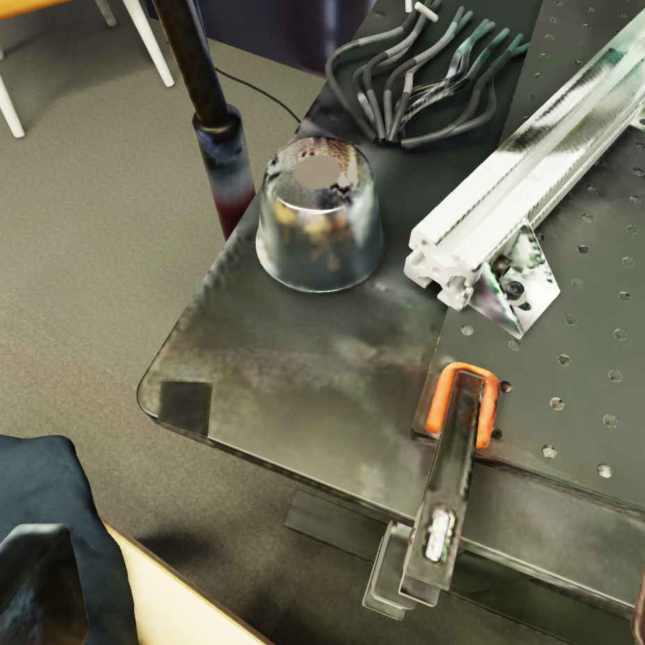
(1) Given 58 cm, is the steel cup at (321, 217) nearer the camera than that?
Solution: yes
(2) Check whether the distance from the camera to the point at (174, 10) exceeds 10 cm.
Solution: yes
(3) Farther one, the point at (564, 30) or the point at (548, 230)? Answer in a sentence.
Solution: Checking the point at (564, 30) against the point at (548, 230), the farther from the camera turns out to be the point at (564, 30).
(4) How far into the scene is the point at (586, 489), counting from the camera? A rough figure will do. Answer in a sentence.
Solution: The distance between the lens and the point at (586, 489) is 23 cm.
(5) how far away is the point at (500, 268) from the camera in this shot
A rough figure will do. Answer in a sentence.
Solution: The point at (500, 268) is at a depth of 26 cm.
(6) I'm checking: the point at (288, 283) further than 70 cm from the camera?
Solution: no
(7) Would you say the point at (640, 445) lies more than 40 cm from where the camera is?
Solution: no
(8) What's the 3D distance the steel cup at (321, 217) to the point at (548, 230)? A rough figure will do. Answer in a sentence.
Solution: A string stretched from the steel cup at (321, 217) to the point at (548, 230) would measure 14 cm.
